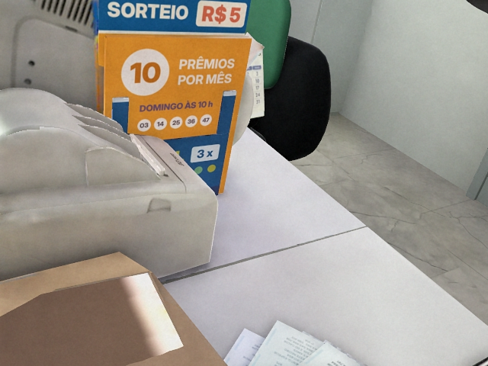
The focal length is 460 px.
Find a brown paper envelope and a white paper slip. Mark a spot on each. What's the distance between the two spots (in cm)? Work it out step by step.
Brown paper envelope: at (38, 286), depth ~ 40.7 cm
White paper slip: at (299, 348), depth ~ 46.5 cm
Offset in the image plane ~ 24.9 cm
Depth offset = 46.5 - 40.7 = 5.8 cm
Straight-line distance = sqrt(offset in the image plane**2 + depth offset**2) = sqrt(24.9**2 + 5.8**2) = 25.6 cm
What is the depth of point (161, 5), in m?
0.52
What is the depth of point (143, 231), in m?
0.48
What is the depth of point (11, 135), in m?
0.38
